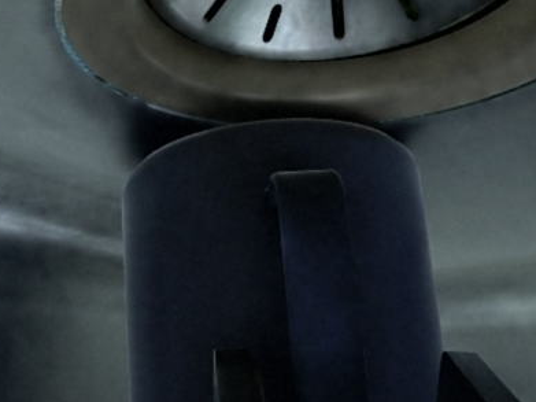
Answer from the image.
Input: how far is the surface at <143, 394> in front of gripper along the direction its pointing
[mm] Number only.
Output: 38
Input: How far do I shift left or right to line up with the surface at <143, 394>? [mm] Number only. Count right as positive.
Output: -43
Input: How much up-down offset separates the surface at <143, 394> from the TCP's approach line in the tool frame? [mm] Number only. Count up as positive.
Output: -19
